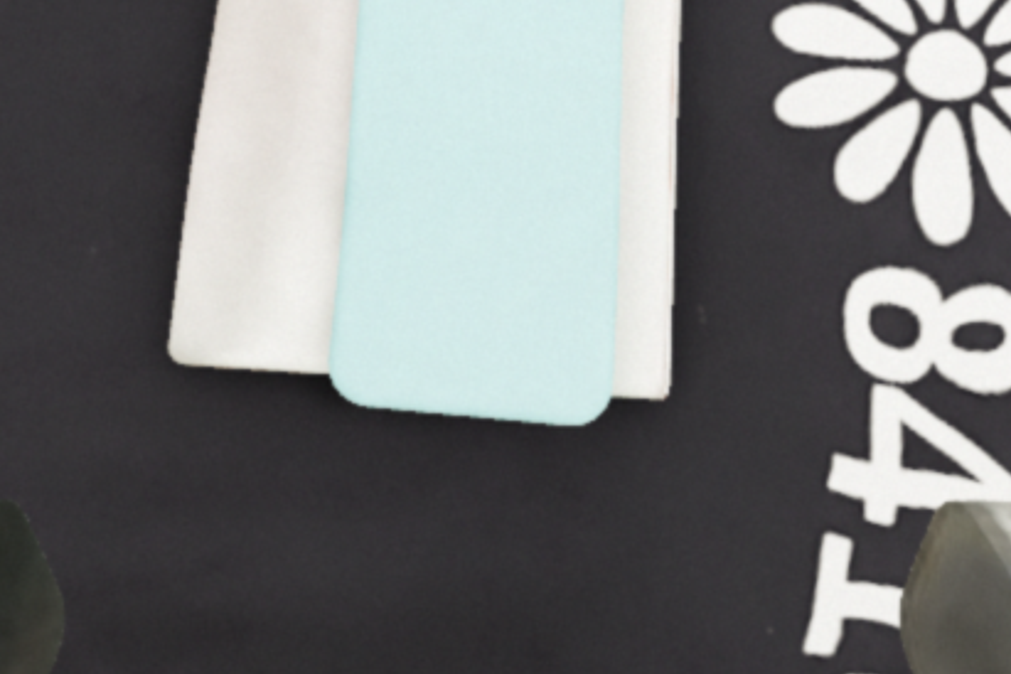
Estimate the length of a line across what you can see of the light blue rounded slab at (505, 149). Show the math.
Actual size ≈ 6.9 cm
Edge pixels: (349, 136), (619, 160)
Apparent size = √((619 − 349)² + (160 − 136)²) = 271 px
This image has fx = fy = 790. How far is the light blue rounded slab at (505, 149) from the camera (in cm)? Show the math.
Depth = focal length × actual size / apparent size = 790 × 6.9 / 271 = 20.1 cm
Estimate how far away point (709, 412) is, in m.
0.23
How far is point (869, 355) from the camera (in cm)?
23.1
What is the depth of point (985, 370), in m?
0.23
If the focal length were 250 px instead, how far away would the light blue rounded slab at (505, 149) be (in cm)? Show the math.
Depth = focal length × actual size / apparent size = 250 × 6.9 / 271 = 6.4 cm
